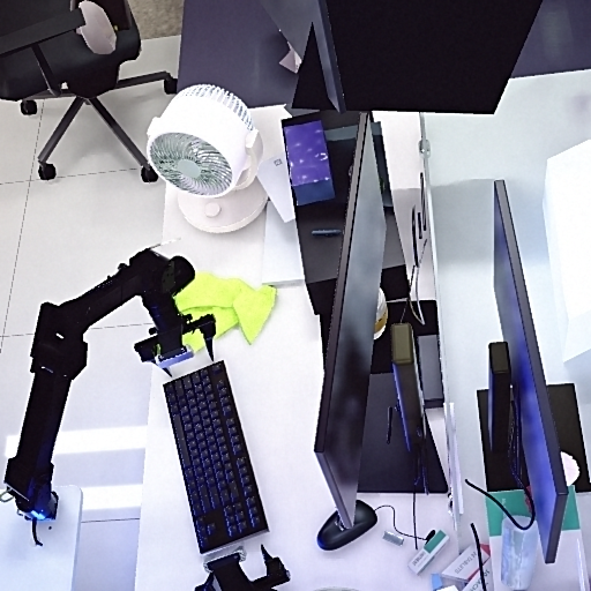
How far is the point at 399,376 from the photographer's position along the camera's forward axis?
1521mm

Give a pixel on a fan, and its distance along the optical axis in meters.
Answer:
(223,178), 1.979 meters

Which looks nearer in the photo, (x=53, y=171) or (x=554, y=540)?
(x=554, y=540)

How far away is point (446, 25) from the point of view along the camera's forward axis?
69.39 inches

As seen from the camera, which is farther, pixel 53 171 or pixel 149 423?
pixel 53 171

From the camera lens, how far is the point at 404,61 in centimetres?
184.2

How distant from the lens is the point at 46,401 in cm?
170.5

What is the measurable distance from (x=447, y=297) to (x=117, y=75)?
5.223 feet

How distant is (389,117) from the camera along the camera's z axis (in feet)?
7.313

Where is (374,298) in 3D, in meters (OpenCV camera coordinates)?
(0.133, 0.005, 1.645)

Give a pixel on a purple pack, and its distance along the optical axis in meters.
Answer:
(301, 163), 1.939 meters

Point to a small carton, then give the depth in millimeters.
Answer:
(435, 541), 1694 millimeters

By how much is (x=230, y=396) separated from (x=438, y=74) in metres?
0.736

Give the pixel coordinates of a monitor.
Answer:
[361, 461]

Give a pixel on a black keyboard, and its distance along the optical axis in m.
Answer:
(227, 509), 1.772 m

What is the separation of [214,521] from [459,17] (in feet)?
3.311

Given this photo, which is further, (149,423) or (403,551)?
(149,423)

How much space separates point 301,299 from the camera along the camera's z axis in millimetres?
2019

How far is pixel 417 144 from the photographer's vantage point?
2.175 metres

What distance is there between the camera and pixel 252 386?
1935mm

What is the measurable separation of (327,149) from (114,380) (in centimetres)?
116.9

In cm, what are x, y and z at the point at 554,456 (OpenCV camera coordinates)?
(33.1, 20.6, 124.8)
